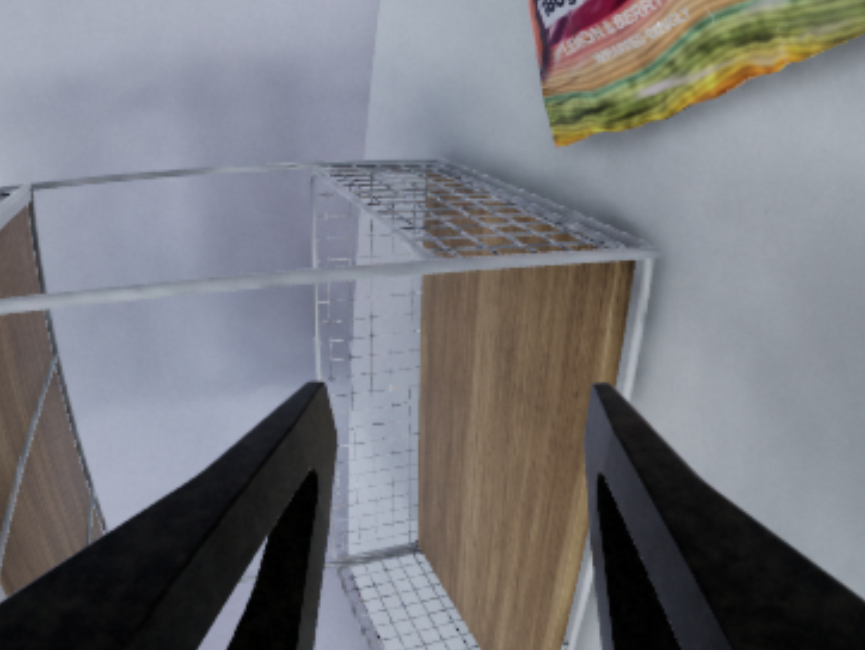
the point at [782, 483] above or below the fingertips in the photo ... Below
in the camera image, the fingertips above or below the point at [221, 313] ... Below
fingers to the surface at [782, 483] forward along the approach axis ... 0.03 meters
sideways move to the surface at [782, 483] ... Right: 0.09 meters
